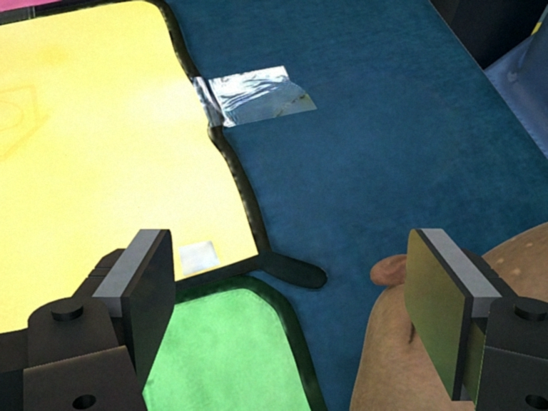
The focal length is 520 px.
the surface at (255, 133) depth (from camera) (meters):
0.396
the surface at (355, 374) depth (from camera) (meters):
0.305
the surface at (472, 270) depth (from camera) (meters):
0.101
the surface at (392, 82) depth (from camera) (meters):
0.423
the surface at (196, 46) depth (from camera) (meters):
0.443
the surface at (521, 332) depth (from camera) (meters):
0.079
